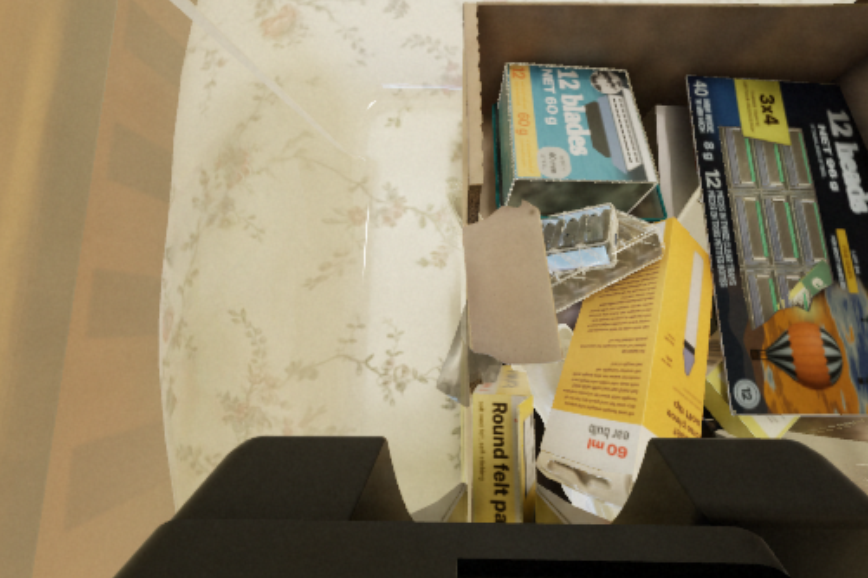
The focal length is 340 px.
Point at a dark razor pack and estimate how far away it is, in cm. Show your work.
Location: (816, 317)
Endpoints: (799, 81), (843, 415)
Span in pixels = sqrt((843 - 799)^2 + (415 - 81)^2) = 337 px
True span: about 19.9 cm
Depth = focal length * true span / span in pixels = 340 * 19.9 / 337 = 20.1 cm
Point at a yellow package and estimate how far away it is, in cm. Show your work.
Location: (501, 440)
Endpoints: (473, 444), (534, 443)
Span in pixels = sqrt((534 - 473)^2 + (444 - 443)^2) = 61 px
True span: about 2.4 cm
Depth = focal length * true span / span in pixels = 340 * 2.4 / 61 = 13.4 cm
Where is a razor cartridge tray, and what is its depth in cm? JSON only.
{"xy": [638, 243], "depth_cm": 16.9}
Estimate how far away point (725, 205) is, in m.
0.198
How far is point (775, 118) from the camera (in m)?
0.213
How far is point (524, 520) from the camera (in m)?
0.108
